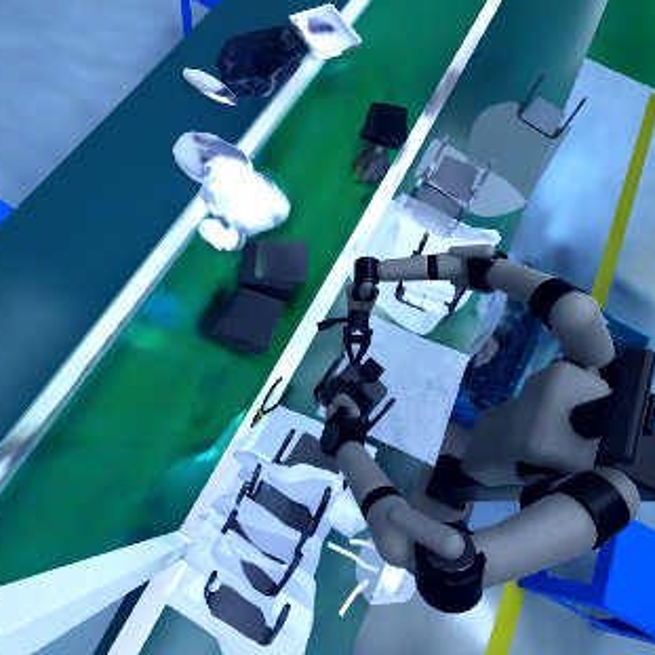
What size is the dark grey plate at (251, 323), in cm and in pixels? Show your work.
True size ≈ 14.2 cm
Edges: (245, 341), (261, 293)
Size in pixels = sqrt((261 - 245)^2 + (341 - 293)^2) = 51 px
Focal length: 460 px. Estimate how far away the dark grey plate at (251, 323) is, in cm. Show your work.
Distance from the camera = focal length * true size / size in pixels = 460 * 14.2 / 51 = 128.1 cm
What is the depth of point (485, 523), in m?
1.865
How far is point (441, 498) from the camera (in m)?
1.615
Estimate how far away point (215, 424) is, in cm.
117.1
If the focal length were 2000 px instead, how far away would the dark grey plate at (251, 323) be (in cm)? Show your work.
Distance from the camera = focal length * true size / size in pixels = 2000 * 14.2 / 51 = 556.9 cm
